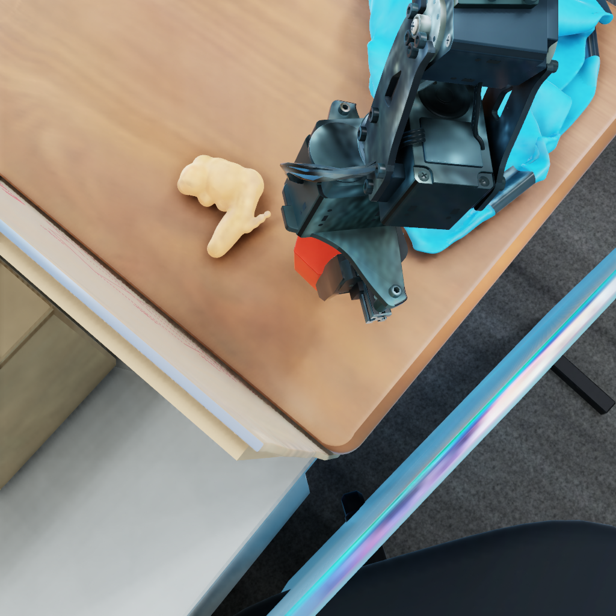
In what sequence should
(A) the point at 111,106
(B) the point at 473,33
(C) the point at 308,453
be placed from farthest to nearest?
1. (A) the point at 111,106
2. (C) the point at 308,453
3. (B) the point at 473,33

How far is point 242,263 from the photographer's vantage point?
42.0cm

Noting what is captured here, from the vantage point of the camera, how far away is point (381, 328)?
0.408 metres

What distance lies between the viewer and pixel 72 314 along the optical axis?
0.808ft

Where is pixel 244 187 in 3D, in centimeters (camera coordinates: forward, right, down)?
(41.5, -3.6, -6.9)

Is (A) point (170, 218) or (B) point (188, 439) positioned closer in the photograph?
(A) point (170, 218)

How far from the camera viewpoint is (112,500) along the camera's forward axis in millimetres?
491

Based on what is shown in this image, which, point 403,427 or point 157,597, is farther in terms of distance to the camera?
point 403,427

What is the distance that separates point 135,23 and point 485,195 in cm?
31.1

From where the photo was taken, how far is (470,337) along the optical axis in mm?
1122

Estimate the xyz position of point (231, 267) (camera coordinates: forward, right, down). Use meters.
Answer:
(0.420, -0.044, -0.023)

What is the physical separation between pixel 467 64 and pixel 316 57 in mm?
261

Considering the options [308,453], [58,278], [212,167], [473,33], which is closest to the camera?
[473,33]

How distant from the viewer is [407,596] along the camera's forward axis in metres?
0.604

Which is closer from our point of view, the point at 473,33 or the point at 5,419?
the point at 473,33

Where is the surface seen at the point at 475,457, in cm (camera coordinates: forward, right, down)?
(106.8, 24.6, 22.0)

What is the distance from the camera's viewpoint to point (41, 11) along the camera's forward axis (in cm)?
47.4

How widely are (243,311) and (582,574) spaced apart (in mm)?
397

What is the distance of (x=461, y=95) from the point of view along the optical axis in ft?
0.826

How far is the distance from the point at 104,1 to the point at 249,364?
0.264 metres

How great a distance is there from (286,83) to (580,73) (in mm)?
183

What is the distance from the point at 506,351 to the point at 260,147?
2.520 ft

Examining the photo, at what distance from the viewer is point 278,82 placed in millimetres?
456
